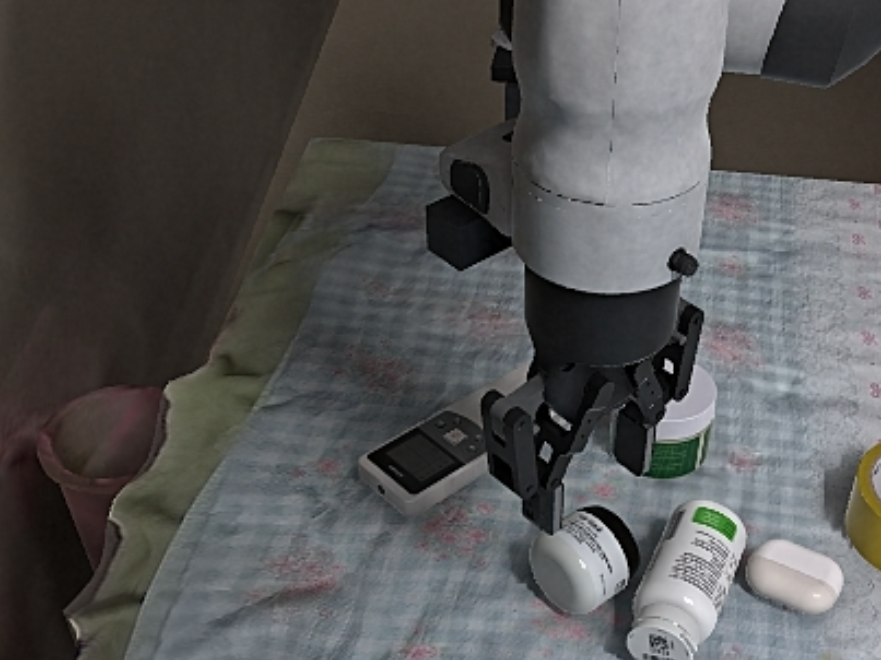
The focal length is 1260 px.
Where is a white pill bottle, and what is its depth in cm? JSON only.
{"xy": [713, 534], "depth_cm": 73.7}
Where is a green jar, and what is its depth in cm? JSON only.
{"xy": [667, 462], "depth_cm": 82.3}
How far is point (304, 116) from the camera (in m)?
2.21
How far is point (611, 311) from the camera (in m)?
0.57
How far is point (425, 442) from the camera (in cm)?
82.3
